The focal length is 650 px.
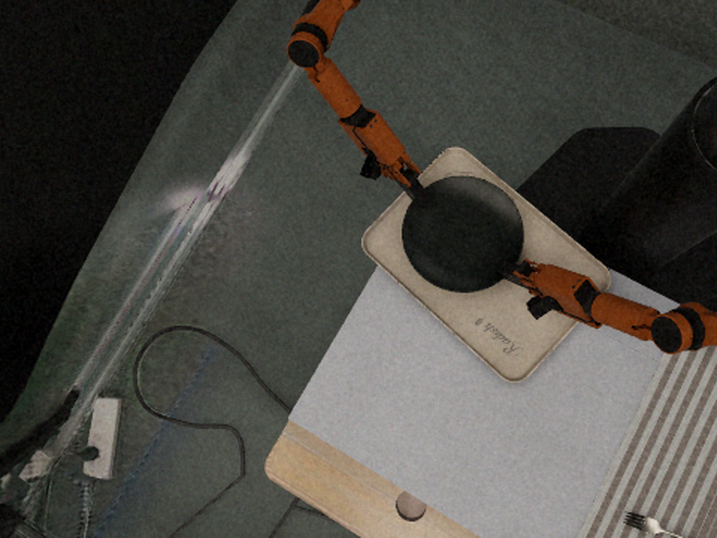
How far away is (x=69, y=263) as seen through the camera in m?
1.693

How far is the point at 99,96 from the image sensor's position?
4.945ft

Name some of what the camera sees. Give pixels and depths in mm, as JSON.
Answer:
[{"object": "black round plate", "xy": [468, 245], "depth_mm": 1128}]

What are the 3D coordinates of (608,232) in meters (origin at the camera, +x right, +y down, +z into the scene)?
(0.437, -0.064, 1.138)

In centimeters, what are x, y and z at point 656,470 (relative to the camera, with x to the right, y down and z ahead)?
(47.8, 32.2, 104.4)

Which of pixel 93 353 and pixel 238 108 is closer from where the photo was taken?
pixel 93 353

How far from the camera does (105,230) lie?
189.8 cm

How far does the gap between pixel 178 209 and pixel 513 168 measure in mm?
957

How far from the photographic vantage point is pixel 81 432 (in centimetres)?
177.6

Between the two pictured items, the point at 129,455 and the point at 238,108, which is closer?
the point at 129,455

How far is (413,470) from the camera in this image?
1.084 meters

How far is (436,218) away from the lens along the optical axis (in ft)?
3.743

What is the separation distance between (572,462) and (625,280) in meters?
0.319

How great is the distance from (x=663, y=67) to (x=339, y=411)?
55.29 inches

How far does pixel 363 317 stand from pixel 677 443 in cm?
55.0

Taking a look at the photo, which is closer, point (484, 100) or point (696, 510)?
point (696, 510)

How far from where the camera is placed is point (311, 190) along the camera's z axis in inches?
73.30

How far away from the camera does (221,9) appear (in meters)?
1.846
